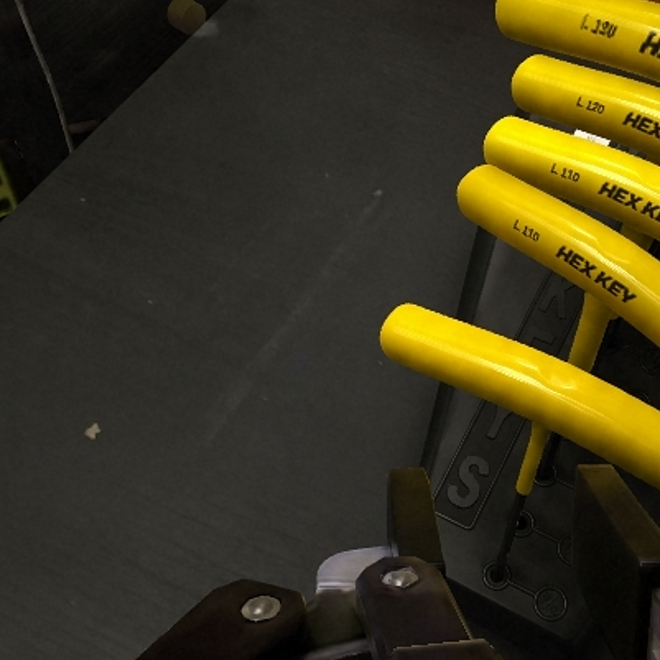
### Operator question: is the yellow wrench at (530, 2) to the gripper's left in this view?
no

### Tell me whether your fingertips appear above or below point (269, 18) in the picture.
below

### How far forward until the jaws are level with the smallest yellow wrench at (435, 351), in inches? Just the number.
1.1

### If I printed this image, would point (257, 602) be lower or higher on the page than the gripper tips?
lower

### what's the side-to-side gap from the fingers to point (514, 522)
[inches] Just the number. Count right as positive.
0.6

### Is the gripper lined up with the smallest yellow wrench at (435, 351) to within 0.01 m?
no

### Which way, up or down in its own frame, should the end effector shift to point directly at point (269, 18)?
up

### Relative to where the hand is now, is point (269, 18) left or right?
left

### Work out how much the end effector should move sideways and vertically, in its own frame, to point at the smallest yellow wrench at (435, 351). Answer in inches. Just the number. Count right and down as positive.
-0.4, -0.9

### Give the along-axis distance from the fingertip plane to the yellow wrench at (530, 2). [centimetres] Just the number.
6.5

